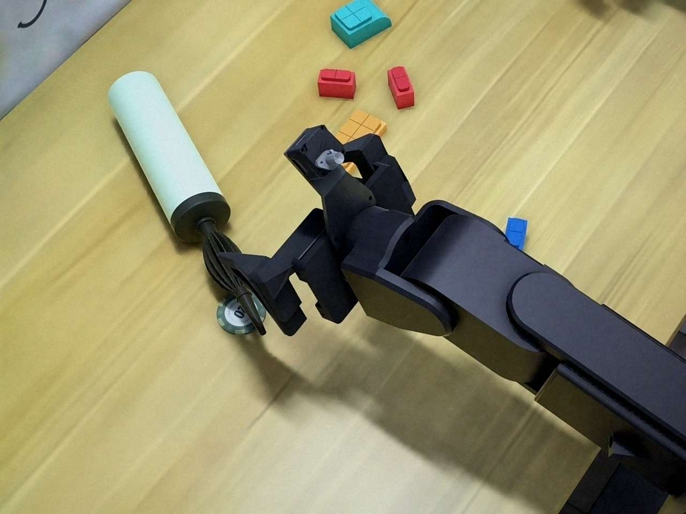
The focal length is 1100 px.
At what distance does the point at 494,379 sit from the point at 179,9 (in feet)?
1.601

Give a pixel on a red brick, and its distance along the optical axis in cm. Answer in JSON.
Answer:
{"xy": [400, 97], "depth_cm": 96.8}

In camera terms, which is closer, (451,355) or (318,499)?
(318,499)

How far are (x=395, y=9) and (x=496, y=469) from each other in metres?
0.465

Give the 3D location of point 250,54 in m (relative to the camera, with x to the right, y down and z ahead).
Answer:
(-0.086, -0.188, 1.029)

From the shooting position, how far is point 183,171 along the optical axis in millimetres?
901

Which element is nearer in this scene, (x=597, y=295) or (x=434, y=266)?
(x=434, y=266)

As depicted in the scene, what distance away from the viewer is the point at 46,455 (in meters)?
0.830

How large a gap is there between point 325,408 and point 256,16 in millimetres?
415

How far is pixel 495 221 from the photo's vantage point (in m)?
0.912

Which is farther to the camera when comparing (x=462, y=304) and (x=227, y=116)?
(x=227, y=116)

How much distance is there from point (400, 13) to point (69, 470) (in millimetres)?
517

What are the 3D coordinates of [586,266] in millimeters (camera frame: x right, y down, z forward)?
(195, 8, 882)

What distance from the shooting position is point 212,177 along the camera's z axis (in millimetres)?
918

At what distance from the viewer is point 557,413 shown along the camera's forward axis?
2.325 ft

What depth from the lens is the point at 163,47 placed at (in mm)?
1042

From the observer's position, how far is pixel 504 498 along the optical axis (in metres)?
0.787

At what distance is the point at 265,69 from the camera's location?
101.8cm

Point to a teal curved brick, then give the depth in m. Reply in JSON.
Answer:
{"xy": [357, 26], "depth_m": 1.010}
